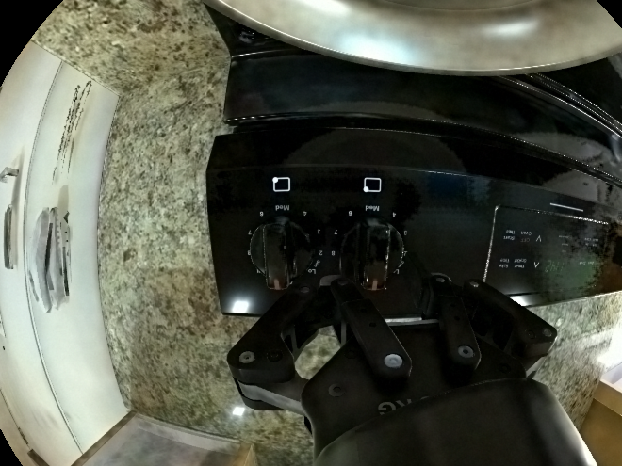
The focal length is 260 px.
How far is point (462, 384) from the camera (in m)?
0.068
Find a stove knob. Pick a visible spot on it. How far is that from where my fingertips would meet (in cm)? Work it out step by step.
Where the fingertips would meet: pixel (377, 264), depth ≈ 17.2 cm
Stove knob: pixel (364, 233), depth ≈ 18.3 cm
Forward = object depth - fingertip depth = 18.3 - 17.2 = 1.1 cm
Right of the fingertips ≈ -0.7 cm
Down from the fingertips ≈ -2.2 cm
Straight-line distance = sqrt(forward^2 + right^2 + down^2) = sqrt(1.1^2 + (-0.7)^2 + (-2.2)^2) = 2.6 cm
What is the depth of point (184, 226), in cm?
30.2
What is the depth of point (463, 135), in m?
0.230
